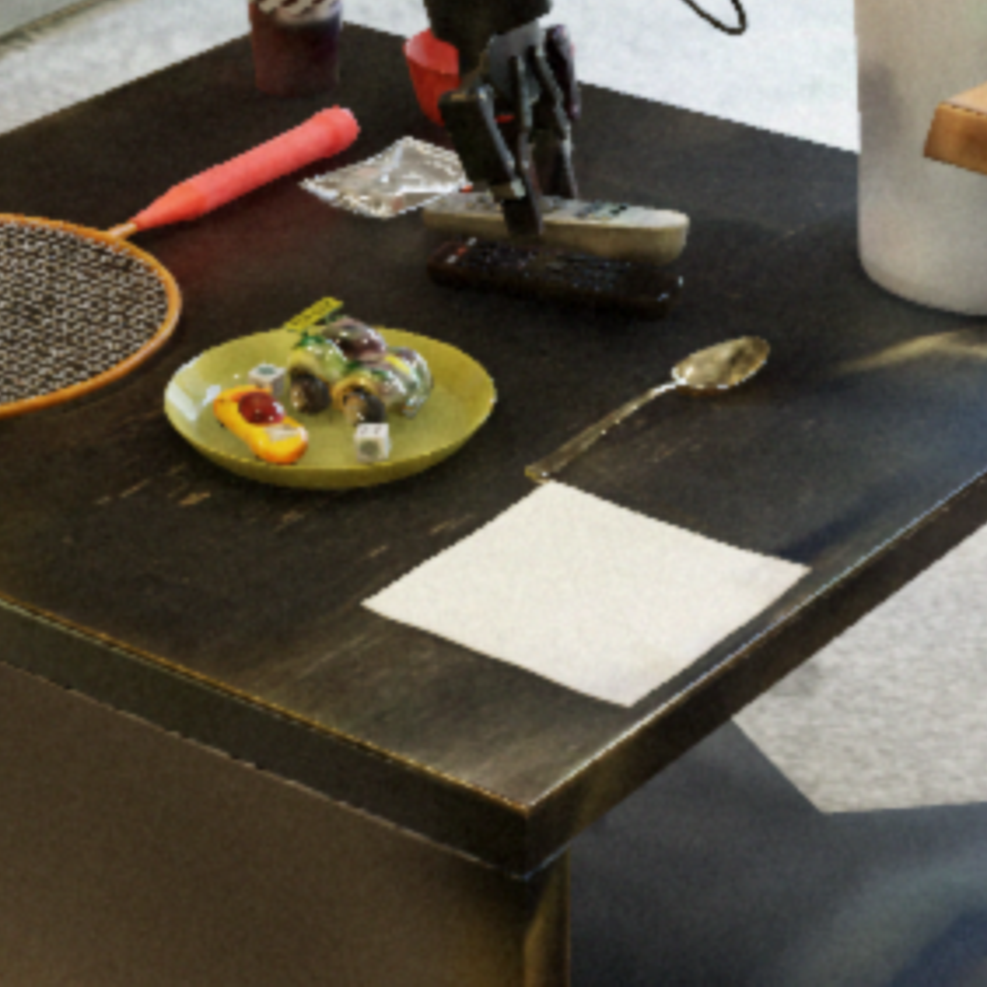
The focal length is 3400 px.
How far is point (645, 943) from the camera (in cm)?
213.2
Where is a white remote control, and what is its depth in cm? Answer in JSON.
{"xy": [656, 229], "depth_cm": 200.1}
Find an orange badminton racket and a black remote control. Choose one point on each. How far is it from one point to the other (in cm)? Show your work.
Orange badminton racket: pixel (222, 180), depth ≈ 218.9 cm
Black remote control: pixel (575, 274), depth ≈ 206.3 cm
Gap in the image plane ≈ 23.4 cm
Depth gap = 218.9 − 206.3 = 12.6 cm
Total distance = √(gap in the image plane² + depth gap²) = √(23.4² + 12.6²) = 26.6 cm
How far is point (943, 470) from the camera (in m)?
1.867
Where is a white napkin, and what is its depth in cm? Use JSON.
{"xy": [526, 603], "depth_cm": 172.6}
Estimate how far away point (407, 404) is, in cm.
190.1
